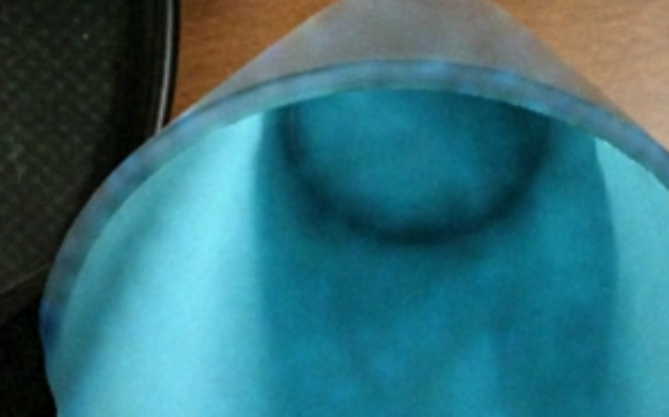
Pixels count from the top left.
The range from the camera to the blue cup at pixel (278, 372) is 13.3 centimeters.
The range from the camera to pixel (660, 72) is 23.8 centimeters.
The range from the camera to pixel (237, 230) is 13.9 centimeters.
